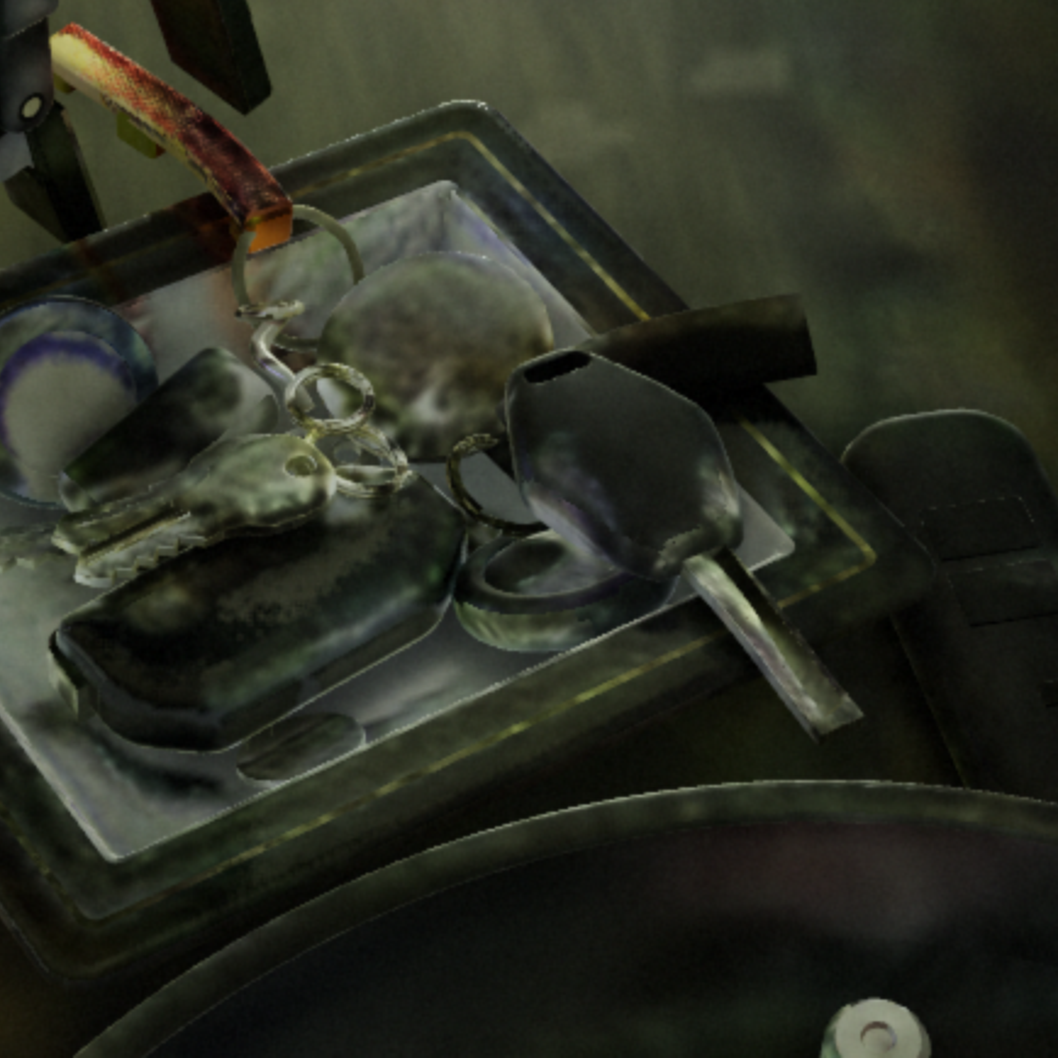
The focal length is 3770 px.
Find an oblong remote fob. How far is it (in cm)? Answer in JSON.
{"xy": [191, 649], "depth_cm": 60.0}
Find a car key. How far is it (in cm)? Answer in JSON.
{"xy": [615, 457], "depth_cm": 61.4}
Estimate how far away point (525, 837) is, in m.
0.542
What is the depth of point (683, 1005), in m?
0.549
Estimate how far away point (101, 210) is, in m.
0.676
